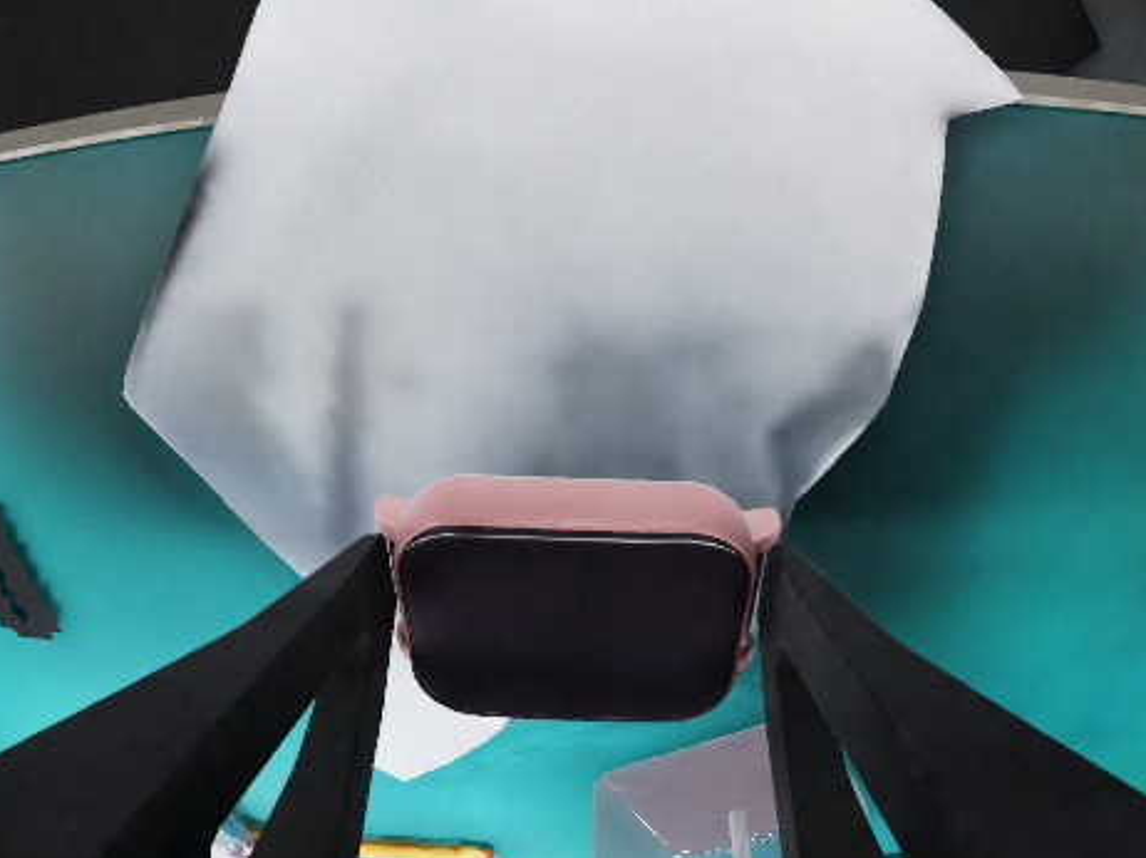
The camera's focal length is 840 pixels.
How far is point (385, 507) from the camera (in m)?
0.108
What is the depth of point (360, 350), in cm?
12.7
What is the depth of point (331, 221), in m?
0.116
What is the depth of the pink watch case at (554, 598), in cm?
10.8
